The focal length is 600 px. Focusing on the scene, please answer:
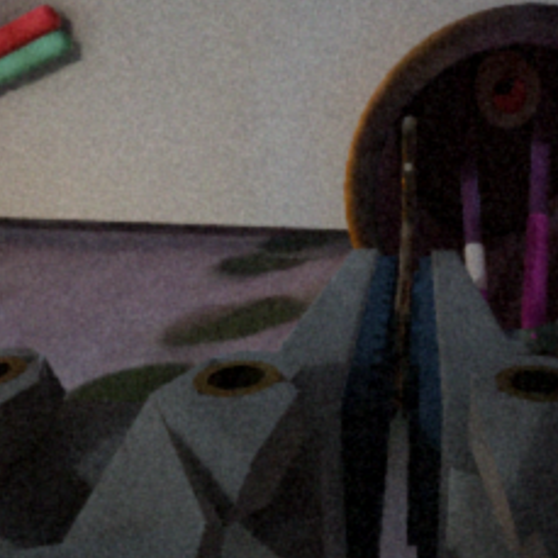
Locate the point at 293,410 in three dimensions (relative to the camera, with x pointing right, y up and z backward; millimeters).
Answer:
(1, -9, -39)

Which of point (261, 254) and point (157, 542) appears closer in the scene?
point (157, 542)

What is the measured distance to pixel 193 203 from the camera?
0.358 meters

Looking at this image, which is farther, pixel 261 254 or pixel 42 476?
pixel 261 254

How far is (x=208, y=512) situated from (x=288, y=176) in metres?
0.314

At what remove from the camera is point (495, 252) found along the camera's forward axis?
29.0cm

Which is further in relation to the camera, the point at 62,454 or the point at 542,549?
the point at 62,454

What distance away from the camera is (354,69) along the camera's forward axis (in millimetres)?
308

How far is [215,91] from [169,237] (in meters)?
0.086

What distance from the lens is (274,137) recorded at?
1.088 ft

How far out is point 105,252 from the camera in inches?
14.02

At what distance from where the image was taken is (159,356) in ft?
0.763

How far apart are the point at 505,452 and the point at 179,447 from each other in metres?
0.019

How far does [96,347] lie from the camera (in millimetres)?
246

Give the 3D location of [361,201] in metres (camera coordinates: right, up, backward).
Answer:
(0.028, 0.024, -0.199)

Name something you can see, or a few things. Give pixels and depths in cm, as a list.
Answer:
- magenta pen (537,281): 20.8 cm

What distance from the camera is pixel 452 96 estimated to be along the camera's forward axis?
0.296 meters

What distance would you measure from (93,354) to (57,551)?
0.221 metres
